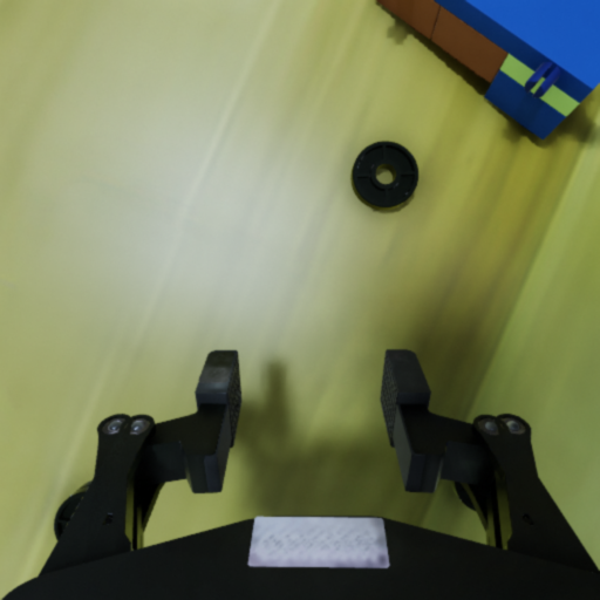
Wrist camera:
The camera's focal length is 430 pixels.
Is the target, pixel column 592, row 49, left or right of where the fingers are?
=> right
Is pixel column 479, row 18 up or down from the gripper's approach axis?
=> It's up.
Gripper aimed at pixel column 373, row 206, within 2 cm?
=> Nope
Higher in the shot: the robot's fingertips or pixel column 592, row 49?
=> In the shot, pixel column 592, row 49 appears higher than the robot's fingertips.
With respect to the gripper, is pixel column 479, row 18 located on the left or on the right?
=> From what I can see, right.
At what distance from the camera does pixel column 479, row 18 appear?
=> 14.9 cm, roughly.
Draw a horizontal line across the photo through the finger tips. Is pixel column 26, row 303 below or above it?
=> Pixel column 26, row 303 appears above the finger tips in the photo.
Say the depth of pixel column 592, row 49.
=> 14.2 cm.
